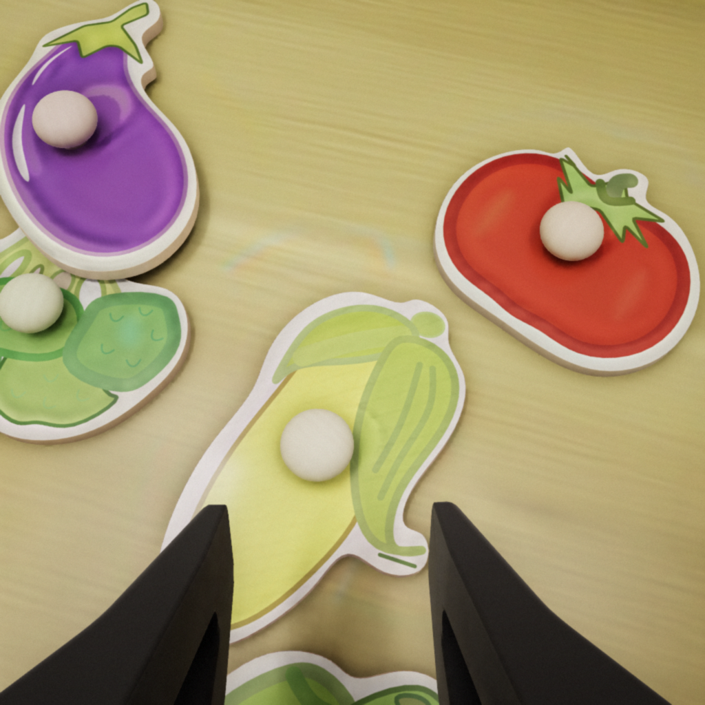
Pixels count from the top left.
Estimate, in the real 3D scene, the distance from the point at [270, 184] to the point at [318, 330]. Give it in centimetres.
Just about 4.0 cm.

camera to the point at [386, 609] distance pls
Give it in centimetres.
Roughly 15.2 cm.

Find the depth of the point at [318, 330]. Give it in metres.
Looks like 0.169 m.

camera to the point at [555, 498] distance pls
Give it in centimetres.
I'd estimate 16.0 cm.

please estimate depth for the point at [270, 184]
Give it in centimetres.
Its depth is about 18.6 cm.

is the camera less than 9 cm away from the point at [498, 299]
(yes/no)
no

